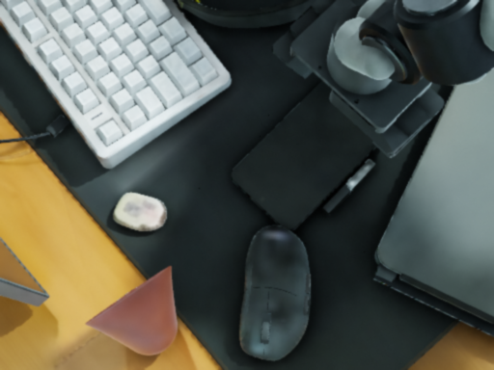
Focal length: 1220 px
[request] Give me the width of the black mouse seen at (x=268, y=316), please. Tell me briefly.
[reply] Roughly 5.6 centimetres.
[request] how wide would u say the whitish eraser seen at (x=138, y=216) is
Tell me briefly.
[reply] Probably around 3.1 centimetres.
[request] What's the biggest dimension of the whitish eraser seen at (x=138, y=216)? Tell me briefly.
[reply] Probably 4.5 centimetres.
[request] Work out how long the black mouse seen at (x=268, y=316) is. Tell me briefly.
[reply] It measures roughly 11.3 centimetres.
